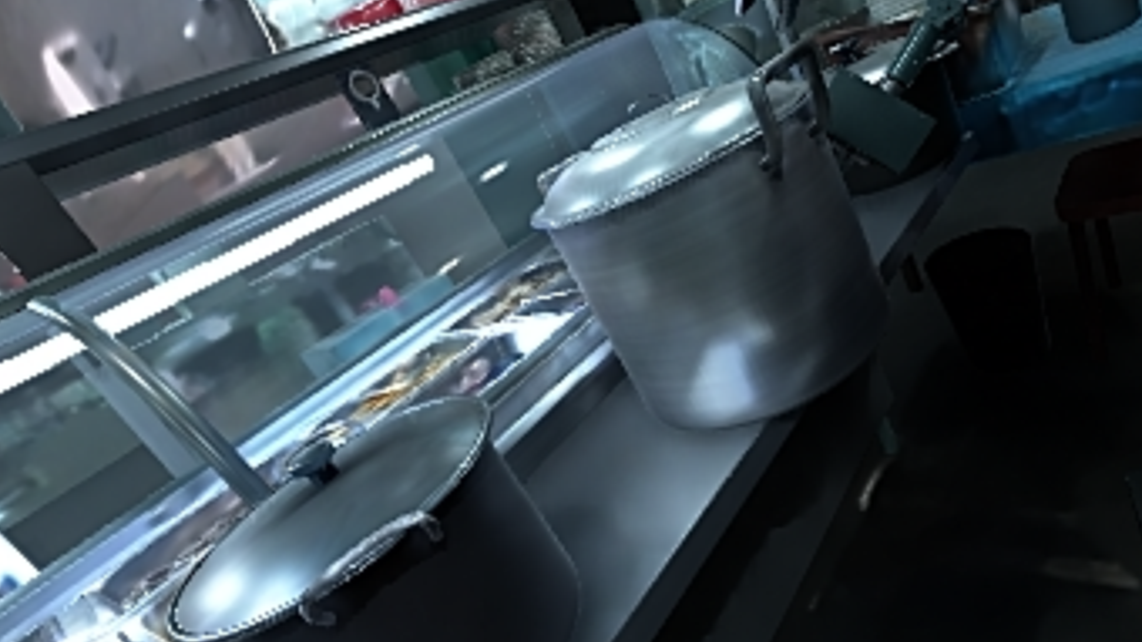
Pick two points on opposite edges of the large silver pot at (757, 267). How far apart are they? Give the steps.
True span: about 32.3 cm
Opposite edges: (605, 335), (849, 195)
Span in the image = sqrt((849 - 605)^2 + (335 - 195)^2) = 281 px
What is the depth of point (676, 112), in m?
0.741
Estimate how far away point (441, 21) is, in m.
1.352
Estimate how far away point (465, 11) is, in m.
1.392
